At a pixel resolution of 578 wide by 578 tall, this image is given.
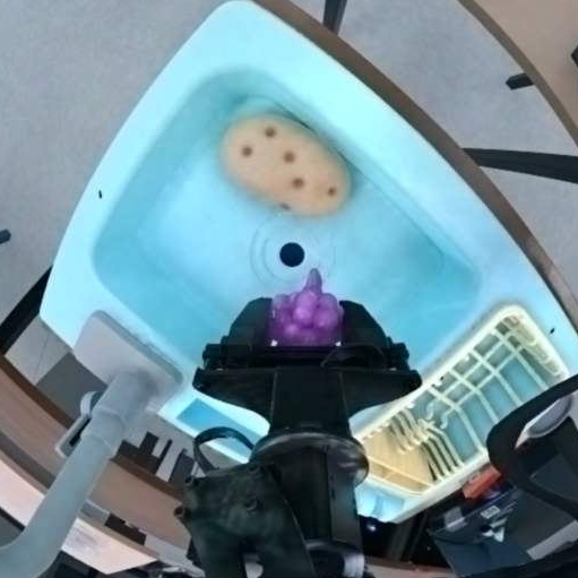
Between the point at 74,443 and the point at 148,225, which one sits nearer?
the point at 74,443

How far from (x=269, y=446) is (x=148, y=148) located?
154 mm

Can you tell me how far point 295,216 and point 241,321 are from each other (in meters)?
0.093

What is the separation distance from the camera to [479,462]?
0.249 m

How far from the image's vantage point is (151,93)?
0.144 metres

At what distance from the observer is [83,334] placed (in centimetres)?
19.9

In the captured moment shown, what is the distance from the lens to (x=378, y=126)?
0.479 ft

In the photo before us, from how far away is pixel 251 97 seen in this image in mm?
193

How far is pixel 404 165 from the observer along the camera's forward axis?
0.503 feet

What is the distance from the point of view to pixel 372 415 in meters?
0.221

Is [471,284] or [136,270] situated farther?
[136,270]

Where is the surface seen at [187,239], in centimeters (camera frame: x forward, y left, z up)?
(23.7, 7.5, 3.5)

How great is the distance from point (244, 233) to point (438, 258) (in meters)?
0.144

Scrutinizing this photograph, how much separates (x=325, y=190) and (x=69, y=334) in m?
0.208

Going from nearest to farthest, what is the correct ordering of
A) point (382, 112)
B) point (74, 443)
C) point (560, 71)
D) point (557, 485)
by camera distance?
1. point (382, 112)
2. point (74, 443)
3. point (560, 71)
4. point (557, 485)

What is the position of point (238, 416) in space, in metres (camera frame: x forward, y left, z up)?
(0.228, 0.036, -0.092)

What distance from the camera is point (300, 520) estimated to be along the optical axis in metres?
0.071

